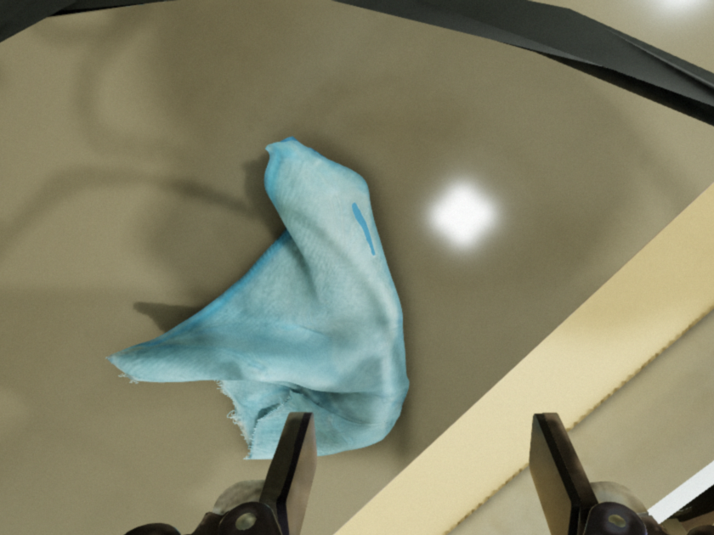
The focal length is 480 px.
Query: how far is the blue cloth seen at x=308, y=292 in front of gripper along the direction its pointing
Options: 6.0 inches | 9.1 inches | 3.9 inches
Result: 3.9 inches
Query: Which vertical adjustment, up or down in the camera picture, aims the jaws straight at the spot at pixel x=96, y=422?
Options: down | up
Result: down
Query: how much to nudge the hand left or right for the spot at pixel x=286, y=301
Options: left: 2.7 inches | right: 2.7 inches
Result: left: 2.7 inches
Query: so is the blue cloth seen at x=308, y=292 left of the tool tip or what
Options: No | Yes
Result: Yes
